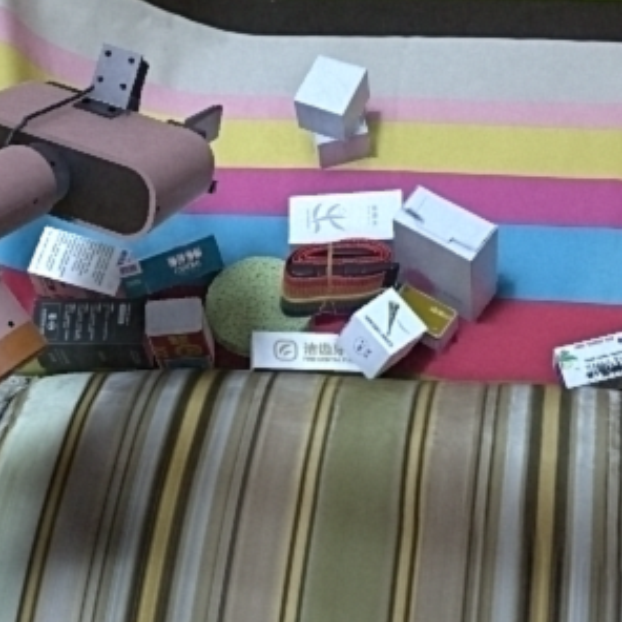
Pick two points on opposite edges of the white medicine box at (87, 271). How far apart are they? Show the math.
True size ~ 6.5 cm
Edge pixels: (34, 258), (119, 279)
Size in the image = sqrt((119 - 34)**2 + (279 - 258)**2) = 88 px
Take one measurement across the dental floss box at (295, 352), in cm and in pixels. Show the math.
True size ~ 7.0 cm
Edge pixels: (250, 350), (348, 355)
Size in the image = sqrt((348 - 250)**2 + (355 - 350)**2) = 98 px
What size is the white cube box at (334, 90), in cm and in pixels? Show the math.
True size ~ 5.5 cm
Edge pixels: (320, 134), (344, 61)
Size in the image = sqrt((344 - 320)**2 + (134 - 61)**2) = 77 px
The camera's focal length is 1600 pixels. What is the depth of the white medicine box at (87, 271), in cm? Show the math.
Distance from the camera = focal length * true size / size in the image = 1600 * 6.5 / 88 = 118.2 cm
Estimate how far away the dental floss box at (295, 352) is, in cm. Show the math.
Distance from the camera = focal length * true size / size in the image = 1600 * 7.0 / 98 = 114.3 cm
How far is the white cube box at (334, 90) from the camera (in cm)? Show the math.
Distance from the camera = focal length * true size / size in the image = 1600 * 5.5 / 77 = 114.3 cm
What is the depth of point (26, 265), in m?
1.189
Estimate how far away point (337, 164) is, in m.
1.219
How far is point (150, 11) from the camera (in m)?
1.250
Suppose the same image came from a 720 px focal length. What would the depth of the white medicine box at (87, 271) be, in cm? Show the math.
Distance from the camera = focal length * true size / size in the image = 720 * 6.5 / 88 = 53.2 cm
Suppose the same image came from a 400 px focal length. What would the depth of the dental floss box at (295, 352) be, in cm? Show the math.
Distance from the camera = focal length * true size / size in the image = 400 * 7.0 / 98 = 28.6 cm
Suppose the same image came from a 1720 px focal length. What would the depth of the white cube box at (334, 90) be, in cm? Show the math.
Distance from the camera = focal length * true size / size in the image = 1720 * 5.5 / 77 = 122.9 cm
